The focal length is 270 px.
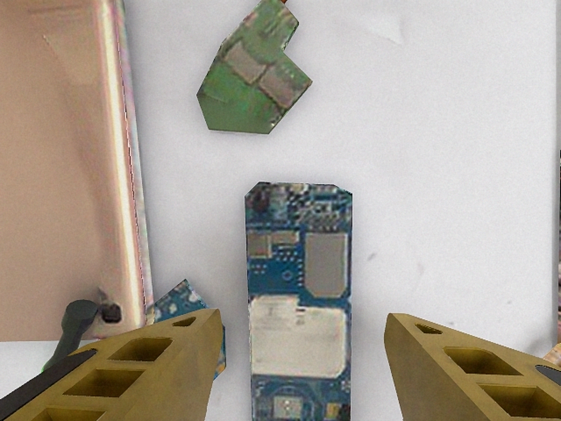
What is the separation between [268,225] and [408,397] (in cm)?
7.3

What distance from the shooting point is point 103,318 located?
0.117 m

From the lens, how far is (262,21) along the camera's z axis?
0.108m

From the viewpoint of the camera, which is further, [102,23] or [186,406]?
[102,23]

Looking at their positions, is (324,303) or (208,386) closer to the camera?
(208,386)

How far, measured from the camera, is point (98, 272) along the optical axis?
0.380 feet

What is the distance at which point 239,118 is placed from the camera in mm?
112

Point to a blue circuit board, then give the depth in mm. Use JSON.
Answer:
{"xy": [286, 236], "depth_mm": 115}

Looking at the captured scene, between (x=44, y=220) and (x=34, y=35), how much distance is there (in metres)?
0.077

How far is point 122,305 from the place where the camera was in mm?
116

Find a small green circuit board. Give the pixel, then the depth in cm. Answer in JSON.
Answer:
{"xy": [240, 67], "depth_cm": 11.0}

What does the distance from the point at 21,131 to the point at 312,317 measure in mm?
149

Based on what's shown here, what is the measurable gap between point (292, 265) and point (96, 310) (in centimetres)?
8.4

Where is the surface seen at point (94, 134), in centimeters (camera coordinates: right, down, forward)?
(-7.8, -3.2, 11.1)

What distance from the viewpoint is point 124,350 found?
0.065 meters

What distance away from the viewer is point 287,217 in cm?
11.4

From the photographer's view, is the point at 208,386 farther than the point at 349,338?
No

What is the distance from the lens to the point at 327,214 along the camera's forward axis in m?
0.112

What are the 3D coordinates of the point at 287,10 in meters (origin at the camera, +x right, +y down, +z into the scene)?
(0.003, -0.080, 0.107)
